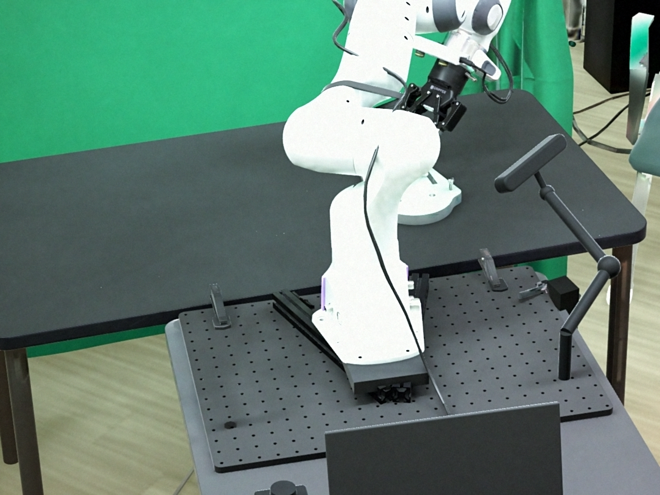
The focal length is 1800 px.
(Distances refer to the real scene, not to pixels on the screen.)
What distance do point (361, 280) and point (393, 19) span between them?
433 millimetres

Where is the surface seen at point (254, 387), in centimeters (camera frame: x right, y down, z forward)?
(-12.5, 23.3, 299.1)

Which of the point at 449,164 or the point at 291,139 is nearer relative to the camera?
the point at 291,139

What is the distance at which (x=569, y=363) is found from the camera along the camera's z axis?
296.0 centimetres

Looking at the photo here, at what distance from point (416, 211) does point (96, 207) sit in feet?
2.088

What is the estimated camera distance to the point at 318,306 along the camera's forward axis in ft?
10.519

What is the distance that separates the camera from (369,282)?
117.28 inches

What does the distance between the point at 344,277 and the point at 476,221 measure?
0.554 metres

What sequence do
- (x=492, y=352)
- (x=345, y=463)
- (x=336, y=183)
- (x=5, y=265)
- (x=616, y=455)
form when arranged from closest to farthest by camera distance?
(x=345, y=463) < (x=616, y=455) < (x=492, y=352) < (x=5, y=265) < (x=336, y=183)

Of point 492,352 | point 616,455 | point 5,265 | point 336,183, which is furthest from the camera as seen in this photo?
point 336,183

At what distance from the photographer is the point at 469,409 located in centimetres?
291.4

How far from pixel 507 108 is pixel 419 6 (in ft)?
2.931

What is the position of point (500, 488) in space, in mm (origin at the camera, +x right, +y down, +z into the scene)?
(244, 344, 2573)

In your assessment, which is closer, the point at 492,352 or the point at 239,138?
the point at 492,352

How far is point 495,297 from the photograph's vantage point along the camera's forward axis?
3.208 m

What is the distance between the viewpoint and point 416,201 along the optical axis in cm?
350.4

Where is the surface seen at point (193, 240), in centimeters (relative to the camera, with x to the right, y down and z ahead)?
(-26.2, -1.3, 344.0)

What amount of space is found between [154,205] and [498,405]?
0.956 meters

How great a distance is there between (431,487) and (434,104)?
1.157 meters

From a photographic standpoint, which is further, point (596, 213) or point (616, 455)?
point (596, 213)

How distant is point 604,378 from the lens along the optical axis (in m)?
2.998

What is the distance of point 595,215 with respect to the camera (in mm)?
3480

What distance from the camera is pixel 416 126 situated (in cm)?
286.5
